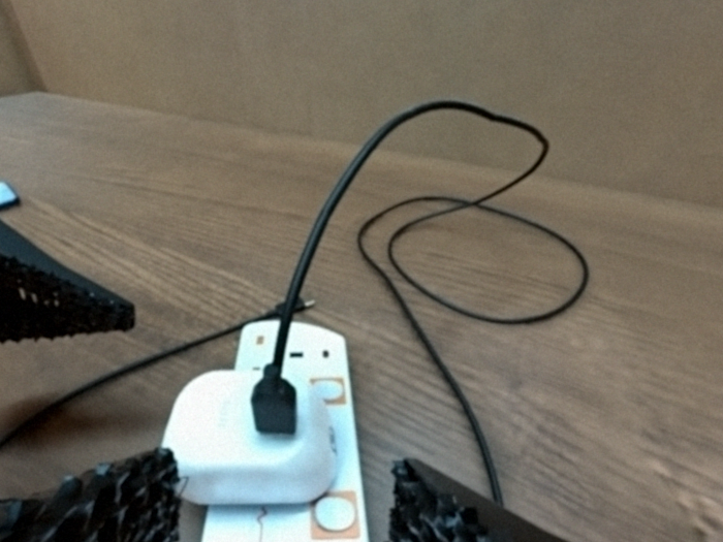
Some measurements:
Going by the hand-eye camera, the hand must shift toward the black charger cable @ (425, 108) up.
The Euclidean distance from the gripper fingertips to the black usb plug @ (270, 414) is 48 mm.
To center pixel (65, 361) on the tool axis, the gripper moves 159 mm to the left and 30 mm down.
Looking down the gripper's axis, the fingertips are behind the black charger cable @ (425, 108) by 80 mm.
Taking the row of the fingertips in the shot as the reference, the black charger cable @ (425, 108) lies above it.
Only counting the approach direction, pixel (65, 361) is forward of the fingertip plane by 153 mm.
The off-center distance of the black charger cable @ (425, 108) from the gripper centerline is 52 mm to the right.
